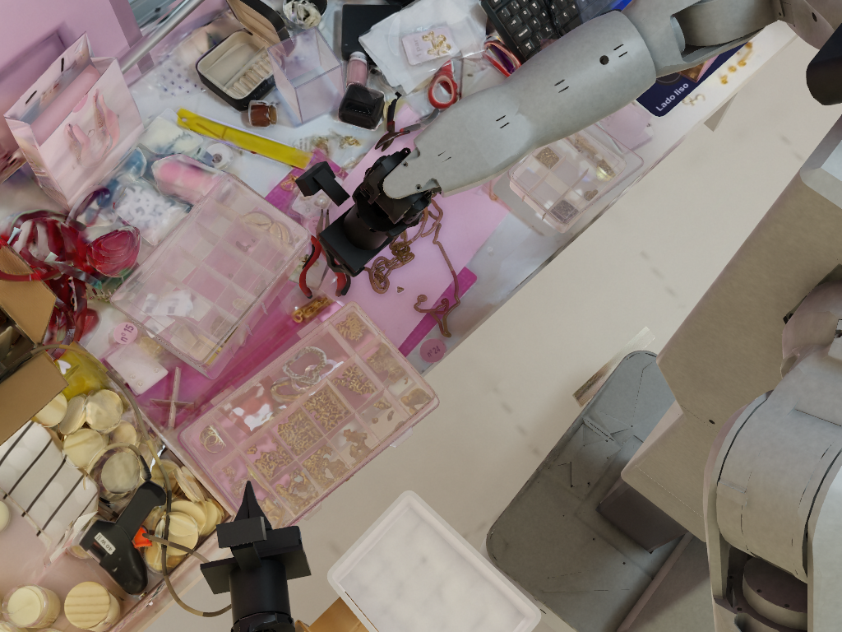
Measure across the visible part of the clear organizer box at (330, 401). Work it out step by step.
True size ≈ 29.0 cm
Edge pixels: (220, 491), (396, 348)
Size in the image = √((396 − 220)² + (491 − 348)²) = 227 px
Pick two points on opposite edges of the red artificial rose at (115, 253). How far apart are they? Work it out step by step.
True size ≈ 6.8 cm
Edge pixels: (86, 253), (138, 253)
Size in the image = 138 − 86 = 52 px
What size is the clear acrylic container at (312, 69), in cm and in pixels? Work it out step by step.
True size ≈ 12.3 cm
Edge pixels: (290, 37), (327, 111)
Size in the image = √((327 − 290)² + (111 − 37)²) = 83 px
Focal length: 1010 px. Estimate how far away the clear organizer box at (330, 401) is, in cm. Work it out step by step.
Distance from the camera = focal length × true size / size in the image = 1010 × 29.0 / 227 = 129.0 cm
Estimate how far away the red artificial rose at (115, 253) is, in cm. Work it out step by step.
Distance from the camera = focal length × true size / size in the image = 1010 × 6.8 / 52 = 132.1 cm
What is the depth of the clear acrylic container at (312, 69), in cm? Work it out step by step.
Distance from the camera = focal length × true size / size in the image = 1010 × 12.3 / 83 = 149.7 cm
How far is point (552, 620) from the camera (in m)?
1.812
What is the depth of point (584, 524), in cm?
179.0
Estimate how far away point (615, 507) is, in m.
1.695
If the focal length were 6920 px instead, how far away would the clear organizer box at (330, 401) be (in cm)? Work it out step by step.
Distance from the camera = focal length × true size / size in the image = 6920 × 29.0 / 227 = 884.1 cm
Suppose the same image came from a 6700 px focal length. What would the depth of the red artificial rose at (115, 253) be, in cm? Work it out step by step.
Distance from the camera = focal length × true size / size in the image = 6700 × 6.8 / 52 = 876.2 cm
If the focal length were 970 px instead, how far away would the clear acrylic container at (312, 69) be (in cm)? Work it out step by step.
Distance from the camera = focal length × true size / size in the image = 970 × 12.3 / 83 = 143.7 cm
